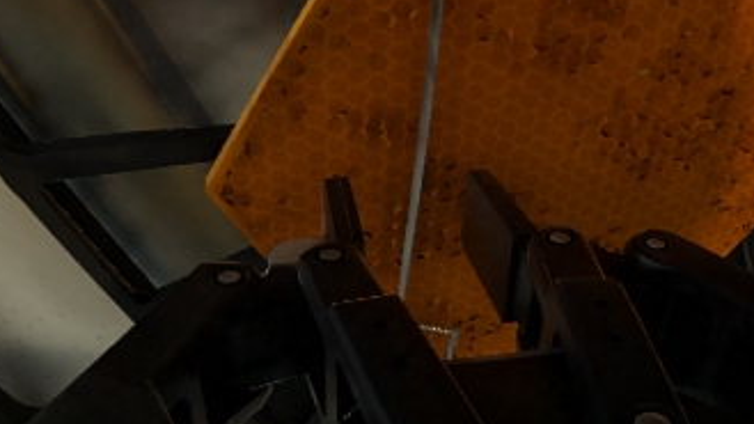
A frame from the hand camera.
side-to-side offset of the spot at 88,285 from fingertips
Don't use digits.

One hundred eleven millimetres left

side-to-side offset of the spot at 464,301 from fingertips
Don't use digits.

Twenty-eight millimetres right

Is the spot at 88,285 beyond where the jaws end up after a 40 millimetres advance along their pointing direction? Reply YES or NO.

YES

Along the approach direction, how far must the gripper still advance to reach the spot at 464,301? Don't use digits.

Twenty-nine millimetres

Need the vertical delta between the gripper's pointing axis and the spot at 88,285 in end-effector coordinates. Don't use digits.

Seventy-eight millimetres down

